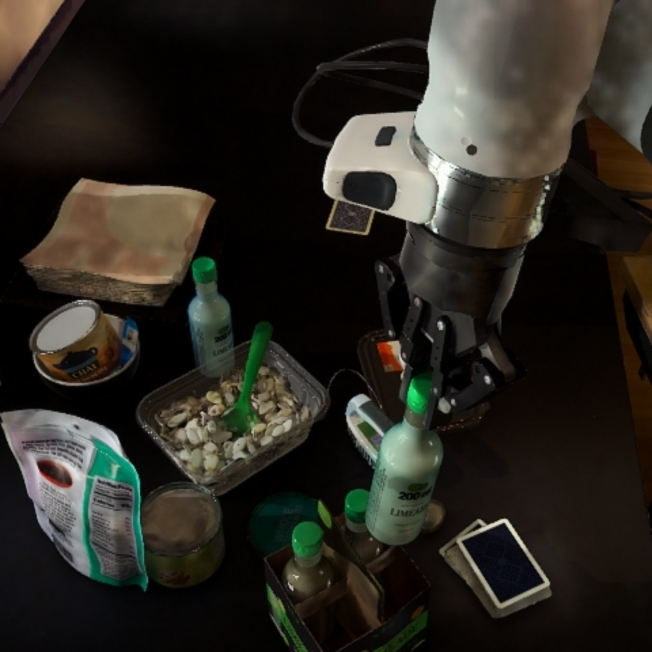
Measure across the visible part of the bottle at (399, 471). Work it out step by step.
True size: about 4.7 cm
Opposite edges: (376, 465), (436, 482)
Size in pixels = sqrt((436 - 376)^2 + (482 - 465)^2) = 62 px
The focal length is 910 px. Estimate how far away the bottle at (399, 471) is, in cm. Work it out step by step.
Distance = focal length * true size / size in pixels = 910 * 4.7 / 62 = 69.0 cm
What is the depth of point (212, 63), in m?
1.636
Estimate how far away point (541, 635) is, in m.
0.903
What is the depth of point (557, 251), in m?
1.334
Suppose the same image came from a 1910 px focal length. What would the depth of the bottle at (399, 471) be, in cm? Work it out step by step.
Distance = focal length * true size / size in pixels = 1910 * 4.7 / 62 = 144.8 cm
